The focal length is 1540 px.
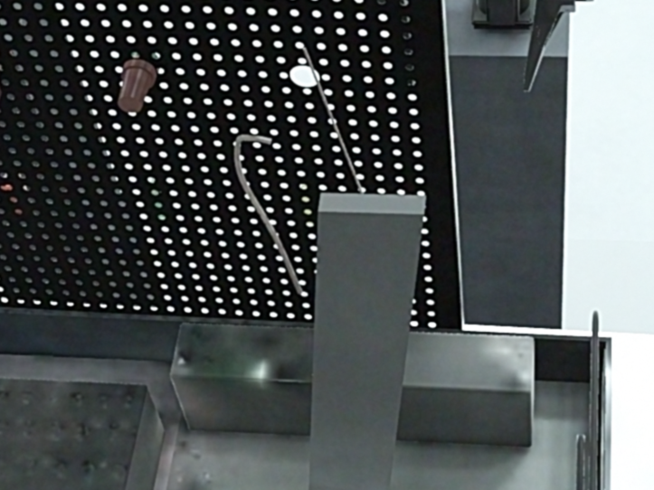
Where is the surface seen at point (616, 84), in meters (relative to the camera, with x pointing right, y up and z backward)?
(0.502, 0.278, -2.667)

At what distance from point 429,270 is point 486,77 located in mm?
383

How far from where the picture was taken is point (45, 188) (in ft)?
6.156

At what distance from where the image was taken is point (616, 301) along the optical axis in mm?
2401

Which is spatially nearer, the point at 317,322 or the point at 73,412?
the point at 317,322

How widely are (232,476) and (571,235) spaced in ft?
4.173

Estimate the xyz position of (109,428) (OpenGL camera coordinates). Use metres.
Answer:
(-0.179, -0.151, -1.272)

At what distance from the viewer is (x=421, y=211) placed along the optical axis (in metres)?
0.774

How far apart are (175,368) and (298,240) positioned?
0.149 meters

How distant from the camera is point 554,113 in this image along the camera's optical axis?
165.7 centimetres

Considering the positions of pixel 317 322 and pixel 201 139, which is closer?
pixel 317 322

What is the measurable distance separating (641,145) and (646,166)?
4.7 cm

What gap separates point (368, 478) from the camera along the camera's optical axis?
100.9cm

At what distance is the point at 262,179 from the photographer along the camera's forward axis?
1248mm

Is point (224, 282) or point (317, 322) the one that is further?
point (224, 282)

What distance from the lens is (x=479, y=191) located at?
1.781 m

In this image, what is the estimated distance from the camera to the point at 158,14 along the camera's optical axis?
1.118 m
